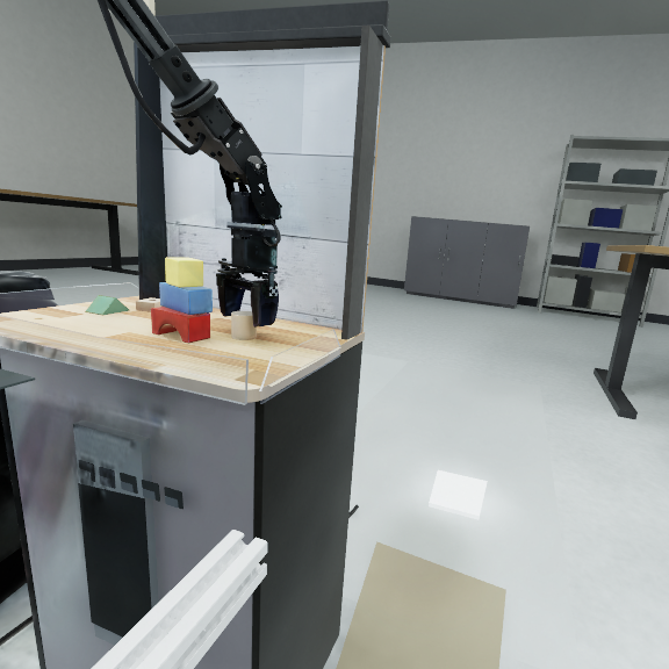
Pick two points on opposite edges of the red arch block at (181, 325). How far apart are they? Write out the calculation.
Actual size ≈ 6.7 cm
Edges: (151, 321), (209, 329)
Size in the image = √((209 − 151)² + (329 − 321)²) = 59 px
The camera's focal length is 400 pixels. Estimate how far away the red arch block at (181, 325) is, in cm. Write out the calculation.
Distance from the camera = focal length × actual size / size in the image = 400 × 6.7 / 59 = 45.4 cm
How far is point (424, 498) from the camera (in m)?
1.08
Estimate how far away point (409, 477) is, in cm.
116.4
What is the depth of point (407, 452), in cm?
130.0
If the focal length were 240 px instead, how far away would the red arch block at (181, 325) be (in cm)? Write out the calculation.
Distance from the camera = focal length × actual size / size in the image = 240 × 6.7 / 59 = 27.3 cm
